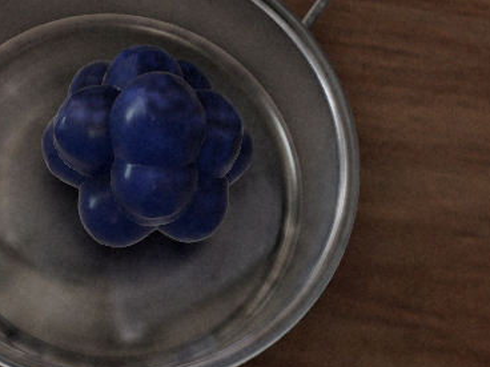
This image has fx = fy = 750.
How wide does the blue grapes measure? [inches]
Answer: 1.5
